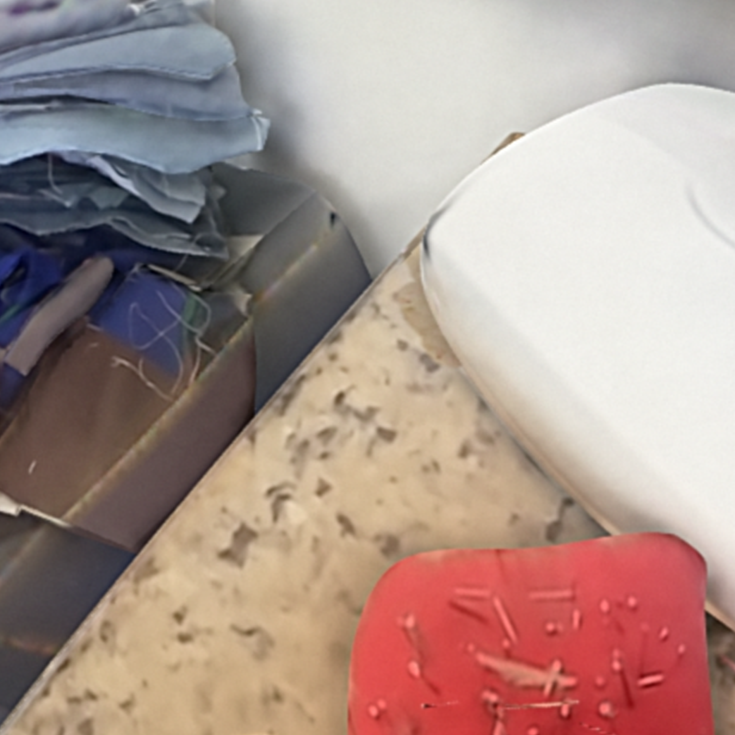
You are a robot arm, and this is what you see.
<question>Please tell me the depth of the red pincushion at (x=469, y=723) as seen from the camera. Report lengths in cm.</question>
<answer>12.3</answer>
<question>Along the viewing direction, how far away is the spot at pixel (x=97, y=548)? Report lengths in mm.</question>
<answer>384</answer>
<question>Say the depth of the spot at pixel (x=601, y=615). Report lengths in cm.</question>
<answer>13.6</answer>
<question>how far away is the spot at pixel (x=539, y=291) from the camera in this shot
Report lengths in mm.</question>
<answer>198</answer>
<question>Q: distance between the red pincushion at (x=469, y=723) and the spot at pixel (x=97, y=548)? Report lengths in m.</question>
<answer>0.319</answer>
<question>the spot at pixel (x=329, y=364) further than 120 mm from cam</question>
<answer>Yes</answer>
